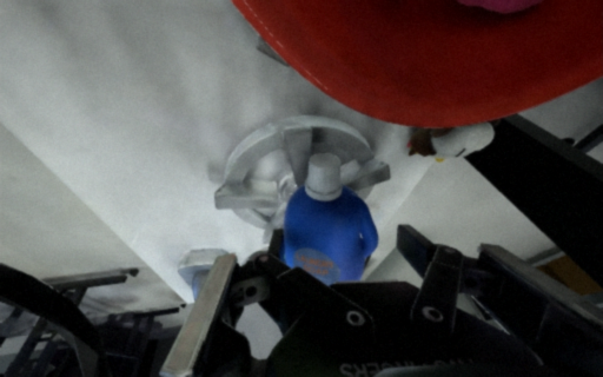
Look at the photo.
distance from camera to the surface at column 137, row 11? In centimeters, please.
9.2 cm.
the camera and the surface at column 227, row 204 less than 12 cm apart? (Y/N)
N.
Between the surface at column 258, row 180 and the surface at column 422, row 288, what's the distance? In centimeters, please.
13.1 cm.
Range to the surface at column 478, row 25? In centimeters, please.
7.2 cm.
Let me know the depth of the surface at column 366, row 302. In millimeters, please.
83 mm.
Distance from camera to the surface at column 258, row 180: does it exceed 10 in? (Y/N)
N.
